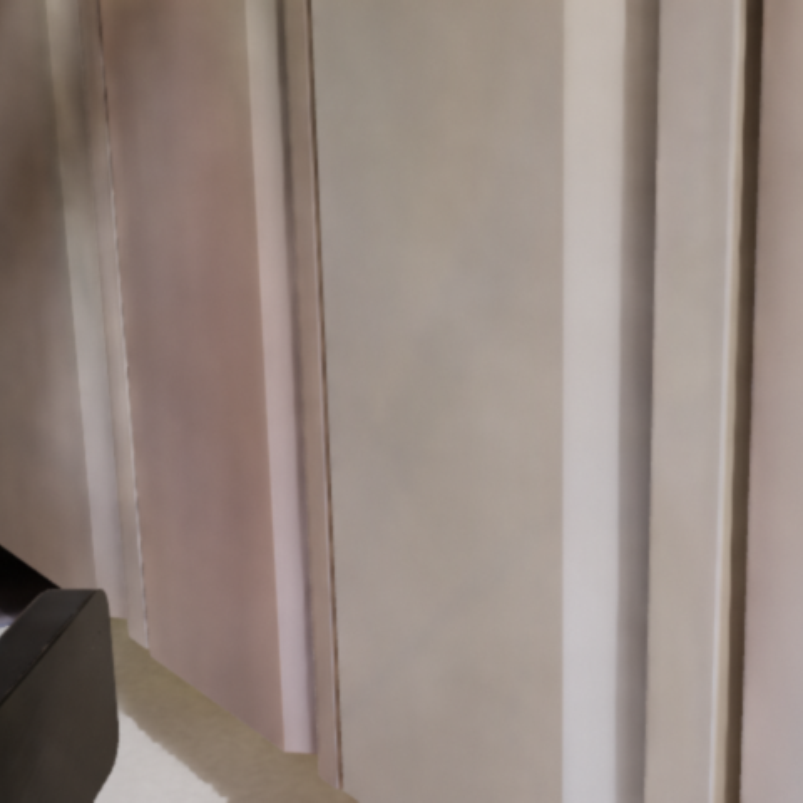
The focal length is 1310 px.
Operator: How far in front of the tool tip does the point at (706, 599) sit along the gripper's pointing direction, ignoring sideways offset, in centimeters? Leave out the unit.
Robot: 10.5
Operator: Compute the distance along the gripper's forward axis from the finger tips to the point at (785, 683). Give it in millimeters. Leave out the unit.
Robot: 90
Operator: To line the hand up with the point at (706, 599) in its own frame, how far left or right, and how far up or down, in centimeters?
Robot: 3.9 right, 4.2 down
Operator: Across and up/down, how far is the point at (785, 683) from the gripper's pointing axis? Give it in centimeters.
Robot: 5.3 right, 5.3 down
